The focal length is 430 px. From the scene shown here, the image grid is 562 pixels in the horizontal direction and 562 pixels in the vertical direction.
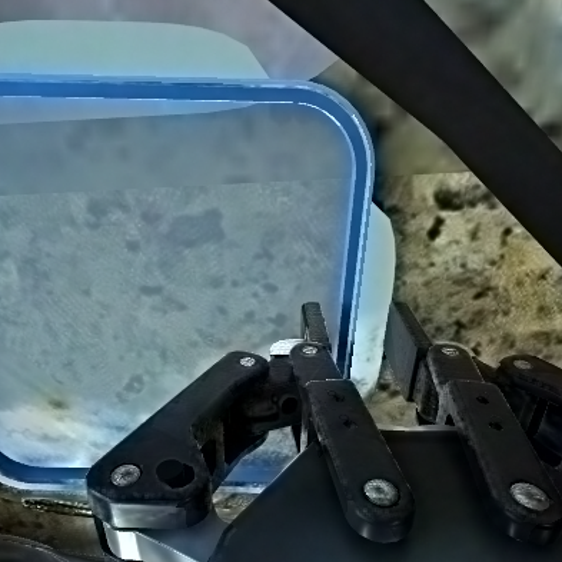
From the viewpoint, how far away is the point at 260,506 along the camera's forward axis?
73 millimetres

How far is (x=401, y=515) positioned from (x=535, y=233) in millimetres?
49

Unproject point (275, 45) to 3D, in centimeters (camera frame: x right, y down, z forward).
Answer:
(-0.5, -17.2, 35.9)

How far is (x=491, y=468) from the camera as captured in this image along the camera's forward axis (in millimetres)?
75

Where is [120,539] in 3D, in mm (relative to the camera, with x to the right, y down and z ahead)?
(-31, 50, 75)

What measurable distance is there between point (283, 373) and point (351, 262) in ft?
0.184

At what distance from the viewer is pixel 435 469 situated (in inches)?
3.24

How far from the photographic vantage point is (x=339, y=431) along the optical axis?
83mm

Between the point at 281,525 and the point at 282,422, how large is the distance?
0.172 ft

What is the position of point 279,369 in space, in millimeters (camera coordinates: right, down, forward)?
(-1, 28, 124)

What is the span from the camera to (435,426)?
0.097 metres

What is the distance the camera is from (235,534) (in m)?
0.068

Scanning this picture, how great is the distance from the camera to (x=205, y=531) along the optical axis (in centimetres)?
7.4

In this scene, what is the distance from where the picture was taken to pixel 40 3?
0.350m

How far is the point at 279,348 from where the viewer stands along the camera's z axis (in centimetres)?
13.7
